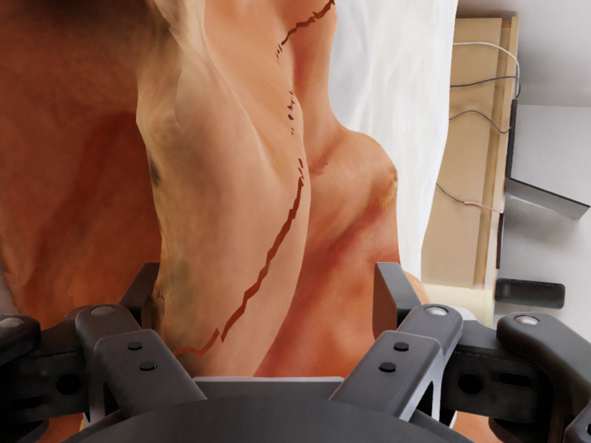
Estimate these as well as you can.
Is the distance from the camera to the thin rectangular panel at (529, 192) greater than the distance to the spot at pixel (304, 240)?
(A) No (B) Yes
(B)
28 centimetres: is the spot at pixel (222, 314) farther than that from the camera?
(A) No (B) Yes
(A)
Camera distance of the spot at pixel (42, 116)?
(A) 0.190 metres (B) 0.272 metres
(A)
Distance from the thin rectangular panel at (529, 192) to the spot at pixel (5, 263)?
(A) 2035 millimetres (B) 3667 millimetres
(A)
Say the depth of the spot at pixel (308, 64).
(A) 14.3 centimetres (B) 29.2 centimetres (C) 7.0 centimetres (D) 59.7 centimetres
(B)
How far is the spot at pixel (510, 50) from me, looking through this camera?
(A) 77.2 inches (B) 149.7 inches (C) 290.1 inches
(A)
